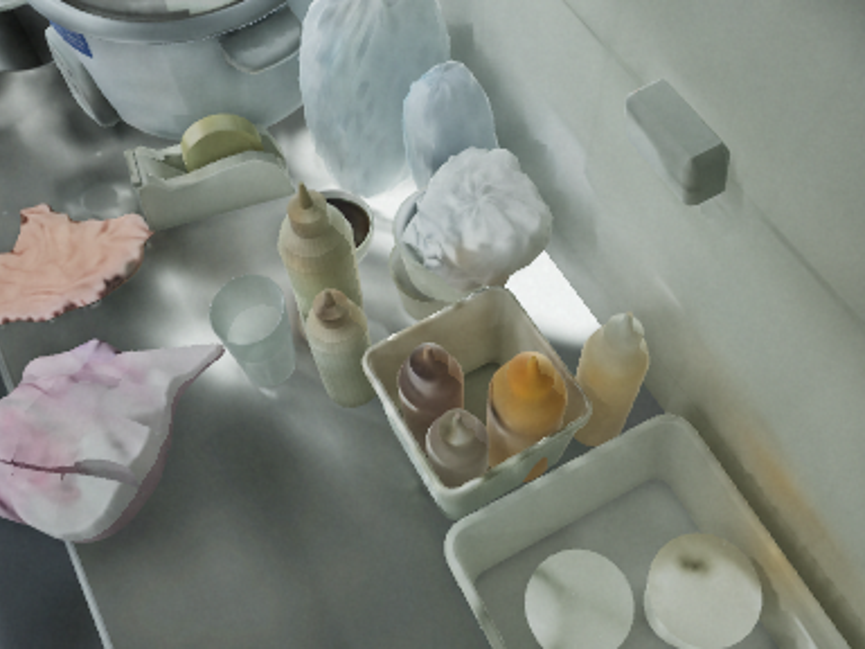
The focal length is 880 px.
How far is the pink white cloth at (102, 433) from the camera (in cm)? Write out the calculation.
True size ≈ 17.0 cm
Edge pixels: (15, 389), (163, 464)
Apparent size = √((163 - 15)² + (464 - 389)²) = 166 px
Distance from the camera = focal length × true size / apparent size = 880 × 17.0 / 166 = 90.1 cm
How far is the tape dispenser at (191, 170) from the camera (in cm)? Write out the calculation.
True size ≈ 19.0 cm
Edge pixels: (133, 186), (281, 147)
Apparent size = √((281 - 133)² + (186 - 147)²) = 153 px
Distance from the camera = focal length × true size / apparent size = 880 × 19.0 / 153 = 109.3 cm
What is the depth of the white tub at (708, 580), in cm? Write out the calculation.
True size ≈ 10.9 cm
Edge pixels: (644, 590), (761, 590)
Apparent size = 761 - 644 = 117 px
Distance from the camera = focal length × true size / apparent size = 880 × 10.9 / 117 = 82.0 cm
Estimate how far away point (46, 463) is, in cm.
88.7
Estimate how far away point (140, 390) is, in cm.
95.5
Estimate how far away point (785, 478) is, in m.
0.823
